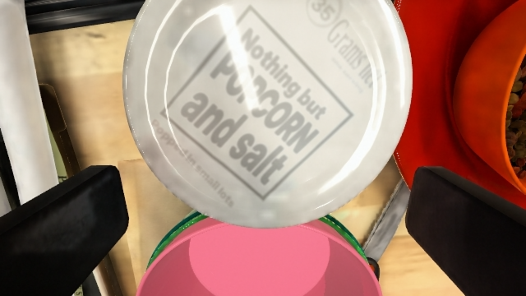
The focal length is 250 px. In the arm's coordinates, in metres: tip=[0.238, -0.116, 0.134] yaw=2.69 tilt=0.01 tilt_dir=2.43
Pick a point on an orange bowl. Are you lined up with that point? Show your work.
Orange bowl: pixel (486, 110)
Spot straight below the gripper: (263, 127)
Offset right in the picture ≈ 0.098 m
Offset up in the picture ≈ 0.018 m
Picture right, in the arm's axes = (cos(yaw), sin(yaw)) = (cos(2.69), sin(2.69)) = (-0.900, 0.436)
Picture up, in the arm's axes = (-sin(yaw), cos(yaw)) = (-0.436, -0.900)
Move = offset right × picture right + offset up × picture up = 0.098 × (-0.900, 0.436) + 0.018 × (-0.436, -0.900) = (-0.096, 0.027) m
Target = tip + move = (0.238, -0.116) + (-0.096, 0.027) = (0.142, -0.089) m
Length of the move = √((-0.096)² + 0.027²) = 0.100 m
Lined up (within 0.02 m)? 0.100 ≥ 0.02, so no
